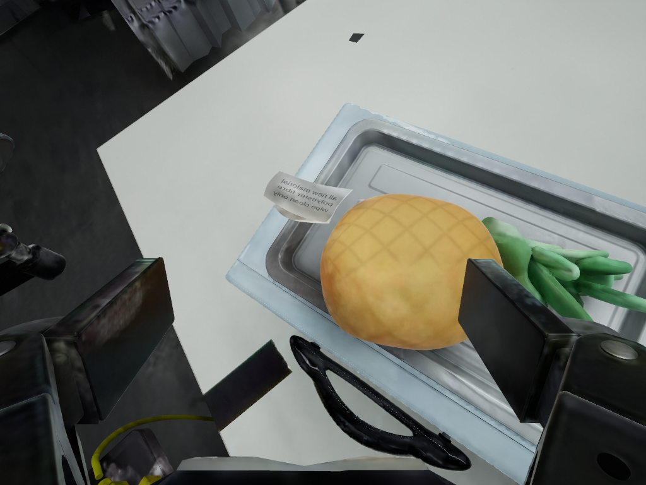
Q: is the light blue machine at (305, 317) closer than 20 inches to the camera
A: yes
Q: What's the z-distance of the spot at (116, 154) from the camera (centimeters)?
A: approximately 64.6 centimeters
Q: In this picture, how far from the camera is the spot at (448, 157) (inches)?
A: approximately 10.0 inches
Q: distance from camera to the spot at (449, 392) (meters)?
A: approximately 0.204 meters
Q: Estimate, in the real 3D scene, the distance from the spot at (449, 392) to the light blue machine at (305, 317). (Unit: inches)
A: approximately 3.9 inches
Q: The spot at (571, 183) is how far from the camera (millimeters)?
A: approximately 230 millimeters
